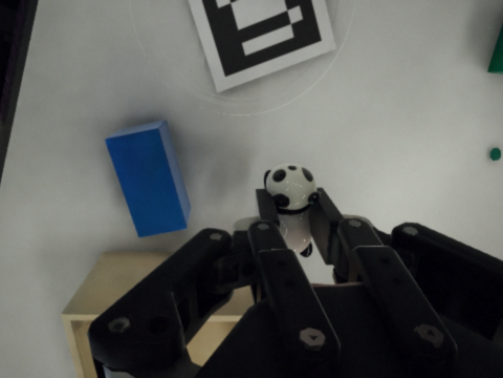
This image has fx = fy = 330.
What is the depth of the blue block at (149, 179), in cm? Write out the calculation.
True size ~ 6.3 cm
Opposite edges: (134, 126), (164, 232)
Size in pixels = sqrt((164 - 134)**2 + (232 - 126)**2) = 110 px
Distance from the camera = focal length * true size / size in pixels = 330 * 6.3 / 110 = 18.9 cm
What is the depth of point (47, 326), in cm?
26.0
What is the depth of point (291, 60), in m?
0.187
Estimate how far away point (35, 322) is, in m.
0.259
